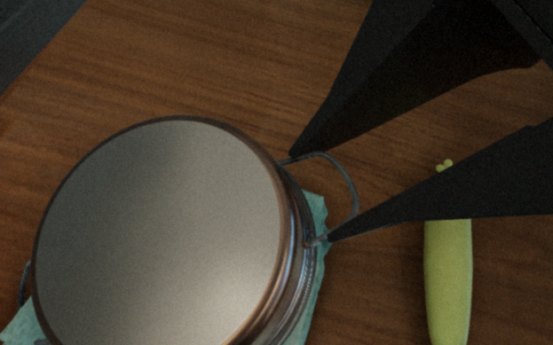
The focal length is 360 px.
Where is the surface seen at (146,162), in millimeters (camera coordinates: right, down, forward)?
(-45, -3, 122)

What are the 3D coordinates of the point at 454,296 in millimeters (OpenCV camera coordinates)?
(77, 54, 153)

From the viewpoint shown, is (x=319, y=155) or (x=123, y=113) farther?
(x=123, y=113)

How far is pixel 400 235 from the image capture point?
0.180 m

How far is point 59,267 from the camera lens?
112mm

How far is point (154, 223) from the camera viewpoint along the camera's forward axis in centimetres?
11.3

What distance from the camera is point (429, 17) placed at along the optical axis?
98mm

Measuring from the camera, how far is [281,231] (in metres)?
0.106

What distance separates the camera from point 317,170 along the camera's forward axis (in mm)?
192

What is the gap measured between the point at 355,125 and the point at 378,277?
0.077 m

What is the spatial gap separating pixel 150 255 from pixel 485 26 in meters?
0.130

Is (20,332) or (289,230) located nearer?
(289,230)

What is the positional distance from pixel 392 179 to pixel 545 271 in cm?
8.9

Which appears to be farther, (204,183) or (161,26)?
(161,26)

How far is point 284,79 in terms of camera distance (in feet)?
0.727

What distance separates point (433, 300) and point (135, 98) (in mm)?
182

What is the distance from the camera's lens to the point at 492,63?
0.457 feet
